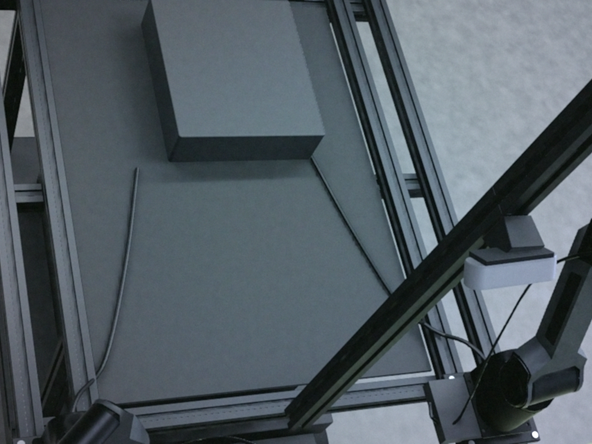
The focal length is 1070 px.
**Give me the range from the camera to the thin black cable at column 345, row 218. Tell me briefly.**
That's 1.62m.

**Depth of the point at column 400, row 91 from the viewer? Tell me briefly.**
I'd say 1.76m.

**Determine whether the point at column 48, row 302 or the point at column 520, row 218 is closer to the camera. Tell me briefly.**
the point at column 520, row 218

